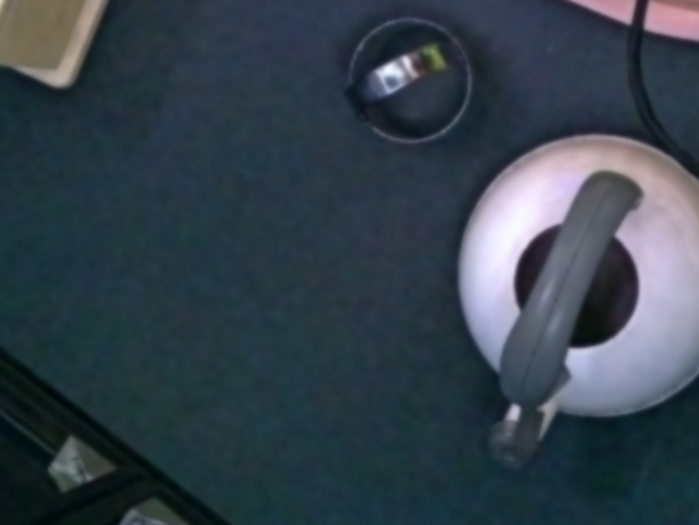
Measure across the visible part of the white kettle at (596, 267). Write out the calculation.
Real size ≈ 12.2 cm
Opposite edges: (572, 137), (623, 414)
Apparent size = √((623 - 572)² + (414 - 137)²) = 282 px
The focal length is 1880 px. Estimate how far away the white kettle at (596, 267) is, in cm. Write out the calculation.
Depth = focal length × real size / apparent size = 1880 × 12.2 / 282 = 81.3 cm
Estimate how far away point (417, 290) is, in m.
0.872
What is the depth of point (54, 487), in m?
0.882
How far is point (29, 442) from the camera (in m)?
0.912
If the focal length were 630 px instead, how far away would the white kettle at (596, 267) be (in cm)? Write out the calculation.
Depth = focal length × real size / apparent size = 630 × 12.2 / 282 = 27.3 cm
